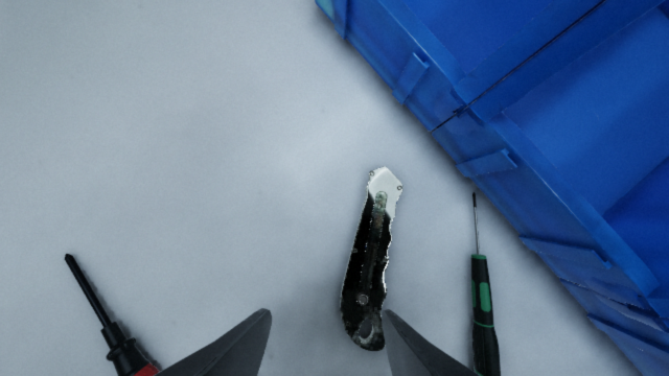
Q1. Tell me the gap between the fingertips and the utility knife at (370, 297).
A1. 0.059 m.

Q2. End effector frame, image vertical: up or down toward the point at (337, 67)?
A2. Up.

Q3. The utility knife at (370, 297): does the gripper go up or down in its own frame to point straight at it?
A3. Down.

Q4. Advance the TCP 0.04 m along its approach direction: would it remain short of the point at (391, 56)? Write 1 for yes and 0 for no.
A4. 1

